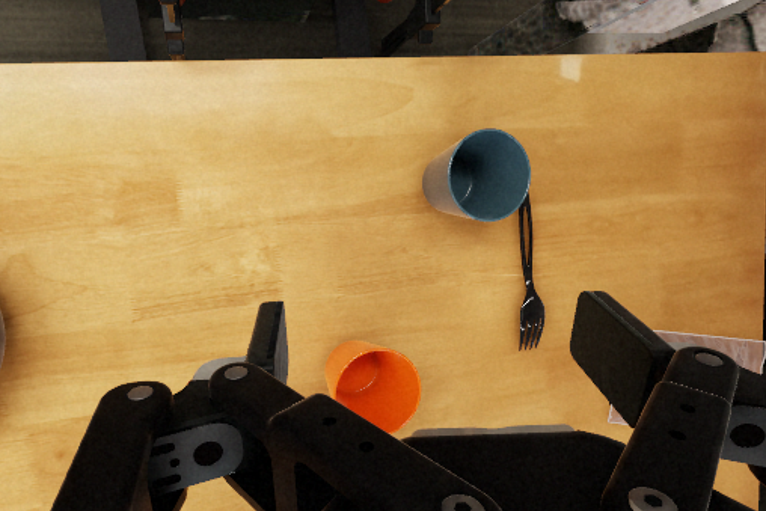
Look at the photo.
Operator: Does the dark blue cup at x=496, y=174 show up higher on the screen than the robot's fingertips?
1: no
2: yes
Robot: 2
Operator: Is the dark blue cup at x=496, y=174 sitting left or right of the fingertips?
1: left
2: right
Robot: 2
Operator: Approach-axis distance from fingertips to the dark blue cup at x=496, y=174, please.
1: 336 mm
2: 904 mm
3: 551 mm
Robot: 1
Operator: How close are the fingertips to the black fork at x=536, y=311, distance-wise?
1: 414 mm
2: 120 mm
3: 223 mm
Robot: 1
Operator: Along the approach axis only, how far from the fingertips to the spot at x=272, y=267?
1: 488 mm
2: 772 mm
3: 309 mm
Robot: 3
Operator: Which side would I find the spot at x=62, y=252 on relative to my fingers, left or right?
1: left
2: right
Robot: 1
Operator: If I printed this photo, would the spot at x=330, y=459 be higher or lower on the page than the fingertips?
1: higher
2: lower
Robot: 2
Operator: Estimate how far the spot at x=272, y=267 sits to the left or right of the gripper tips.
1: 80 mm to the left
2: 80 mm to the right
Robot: 1
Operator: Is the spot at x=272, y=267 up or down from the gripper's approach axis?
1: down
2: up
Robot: 1
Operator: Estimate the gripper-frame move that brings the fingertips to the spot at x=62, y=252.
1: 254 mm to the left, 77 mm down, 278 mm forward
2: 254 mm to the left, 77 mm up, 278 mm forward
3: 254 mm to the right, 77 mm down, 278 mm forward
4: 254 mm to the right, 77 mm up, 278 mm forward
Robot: 1
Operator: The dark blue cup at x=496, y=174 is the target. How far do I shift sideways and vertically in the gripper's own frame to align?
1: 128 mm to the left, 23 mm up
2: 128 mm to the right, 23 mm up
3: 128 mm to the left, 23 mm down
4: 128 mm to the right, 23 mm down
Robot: 4
